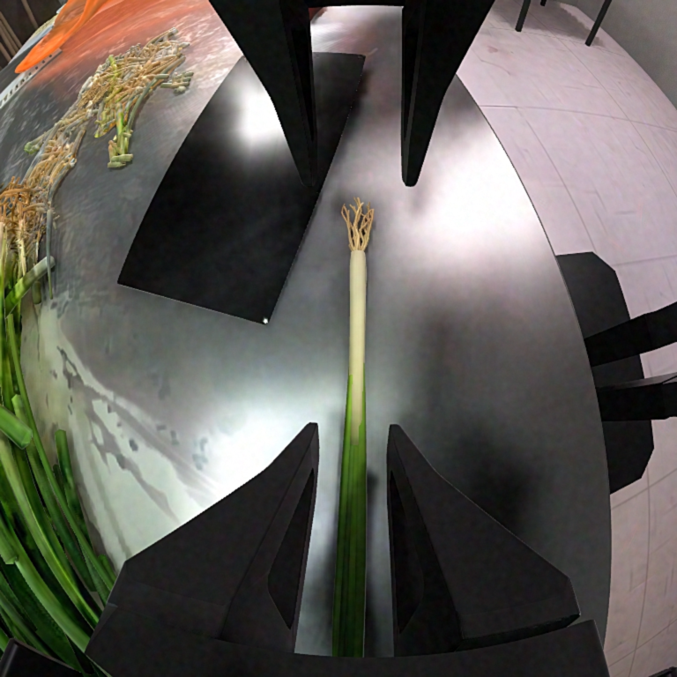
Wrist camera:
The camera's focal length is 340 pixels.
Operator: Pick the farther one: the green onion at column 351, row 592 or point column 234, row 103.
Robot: Point column 234, row 103
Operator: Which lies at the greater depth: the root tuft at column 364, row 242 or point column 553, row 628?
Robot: The root tuft at column 364, row 242
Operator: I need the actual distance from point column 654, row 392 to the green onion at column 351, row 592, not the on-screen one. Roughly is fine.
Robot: Approx. 47 centimeters
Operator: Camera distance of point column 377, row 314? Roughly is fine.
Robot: Approx. 13 centimeters
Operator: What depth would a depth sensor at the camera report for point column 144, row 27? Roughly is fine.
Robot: Approx. 22 centimeters
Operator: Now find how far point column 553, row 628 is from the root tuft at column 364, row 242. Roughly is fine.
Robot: Approx. 14 centimeters
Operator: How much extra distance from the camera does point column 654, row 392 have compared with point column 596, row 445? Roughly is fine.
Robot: Approx. 20 centimeters
